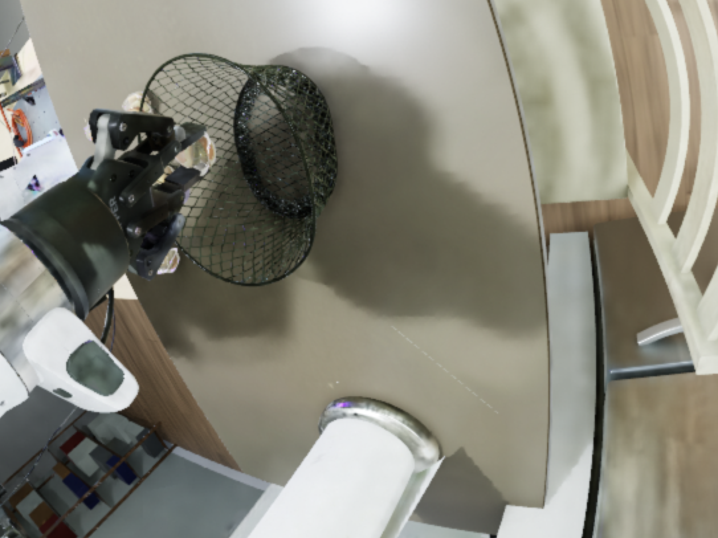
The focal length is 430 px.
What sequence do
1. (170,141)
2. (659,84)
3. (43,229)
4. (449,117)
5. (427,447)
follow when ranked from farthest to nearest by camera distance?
(659,84) > (427,447) > (449,117) > (170,141) > (43,229)

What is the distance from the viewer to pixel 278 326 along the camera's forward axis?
1.795 ft

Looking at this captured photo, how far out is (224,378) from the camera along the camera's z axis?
683 millimetres

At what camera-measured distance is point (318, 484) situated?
44.9 centimetres

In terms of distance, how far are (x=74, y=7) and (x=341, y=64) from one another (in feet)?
1.366

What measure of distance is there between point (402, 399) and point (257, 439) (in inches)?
14.60

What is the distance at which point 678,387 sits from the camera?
539 millimetres

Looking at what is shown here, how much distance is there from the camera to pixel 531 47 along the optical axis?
0.504m

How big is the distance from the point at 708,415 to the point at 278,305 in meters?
0.651

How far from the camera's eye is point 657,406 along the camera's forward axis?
0.533 m

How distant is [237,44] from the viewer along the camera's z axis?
363mm

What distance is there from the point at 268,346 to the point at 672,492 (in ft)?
1.957

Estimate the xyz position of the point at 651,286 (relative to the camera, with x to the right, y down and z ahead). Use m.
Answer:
(0.628, 0.045, 0.774)

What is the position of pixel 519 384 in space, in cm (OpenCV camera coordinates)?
(17.5, 12.5, 43.2)

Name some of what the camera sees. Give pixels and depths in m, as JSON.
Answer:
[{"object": "cream wooden chair", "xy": [561, 3], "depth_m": 0.454}, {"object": "clear plastic food package", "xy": [198, 154], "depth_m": 0.310}, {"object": "black wire mesh basket", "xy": [334, 176], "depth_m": 0.394}, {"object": "silver metallic ring", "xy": [360, 404], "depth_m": 0.535}]

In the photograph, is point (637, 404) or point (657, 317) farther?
point (657, 317)

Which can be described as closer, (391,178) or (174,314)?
(391,178)

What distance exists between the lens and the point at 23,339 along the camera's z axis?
0.506ft
